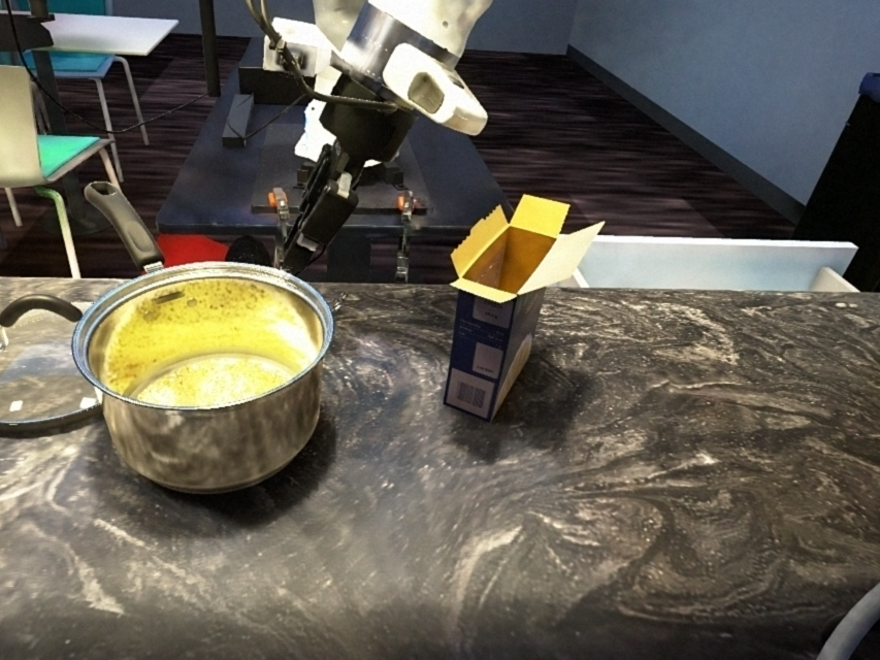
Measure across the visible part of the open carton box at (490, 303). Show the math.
Actual span ≈ 18.5 cm
Opposite edges: (445, 384), (549, 200)
Span in pixels = √((549 − 445)² + (384 − 200)²) = 211 px
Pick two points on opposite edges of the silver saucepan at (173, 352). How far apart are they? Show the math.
Actual span ≈ 18.3 cm
Opposite edges: (87, 309), (316, 425)
Span in pixels = √((316 − 87)² + (425 − 309)²) = 257 px
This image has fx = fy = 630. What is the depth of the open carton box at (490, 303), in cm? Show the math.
Depth = focal length × actual span / span in pixels = 630 × 18.5 / 211 = 55.2 cm
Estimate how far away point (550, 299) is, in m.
0.69
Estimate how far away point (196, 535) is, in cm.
41.6
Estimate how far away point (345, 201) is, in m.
0.51
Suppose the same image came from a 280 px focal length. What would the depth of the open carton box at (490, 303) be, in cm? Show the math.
Depth = focal length × actual span / span in pixels = 280 × 18.5 / 211 = 24.5 cm
